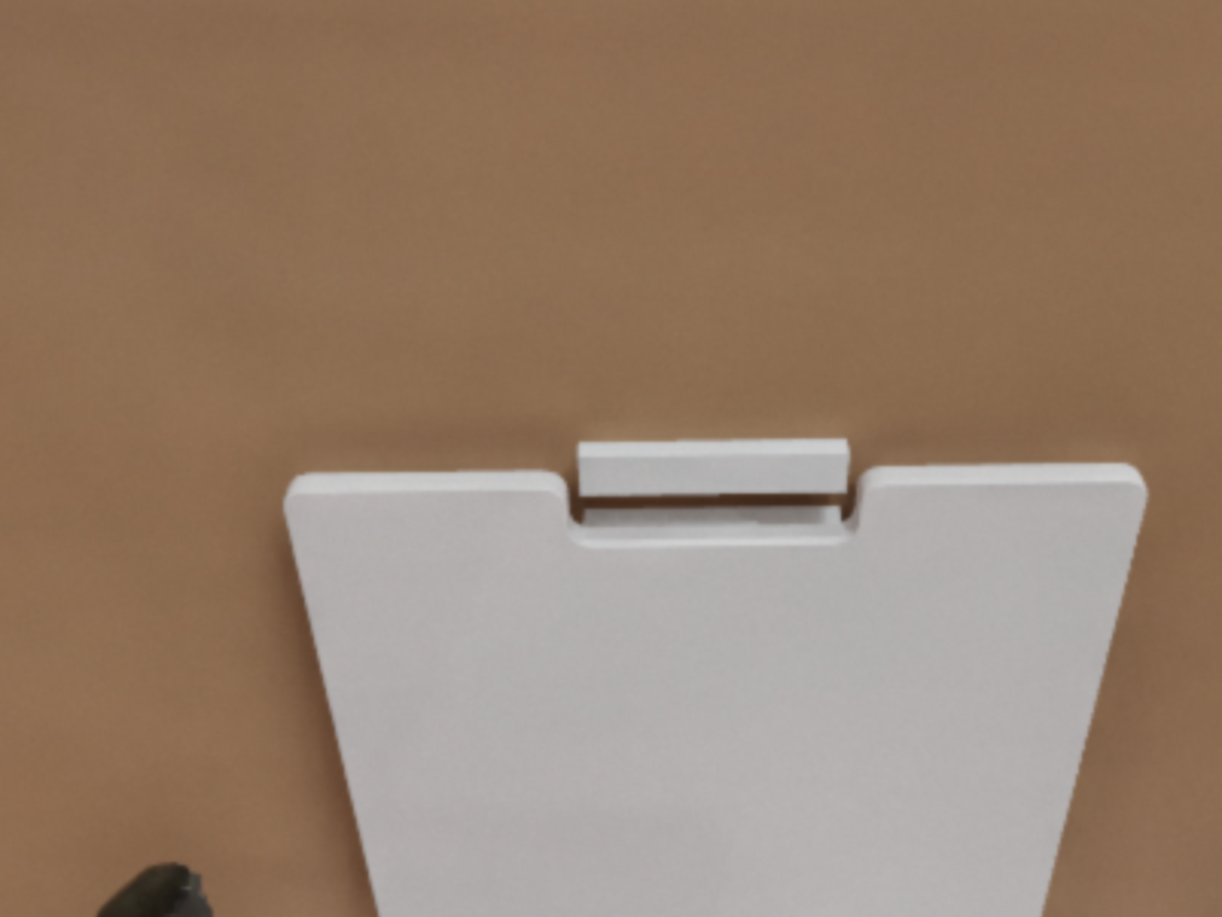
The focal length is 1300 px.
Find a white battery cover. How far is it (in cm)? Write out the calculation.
Pixel: (699, 790)
Opposite edges: (335, 728), (1090, 718)
Size in the image = √((1090 − 335)² + (728 − 718)²) = 755 px
Physical size ≈ 5.9 cm
Distance = focal length × physical size ÷ size in the image = 1300 × 5.9 ÷ 755 = 10.2 cm
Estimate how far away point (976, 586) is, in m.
0.093
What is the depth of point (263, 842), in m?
0.114
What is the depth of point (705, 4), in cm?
7.2
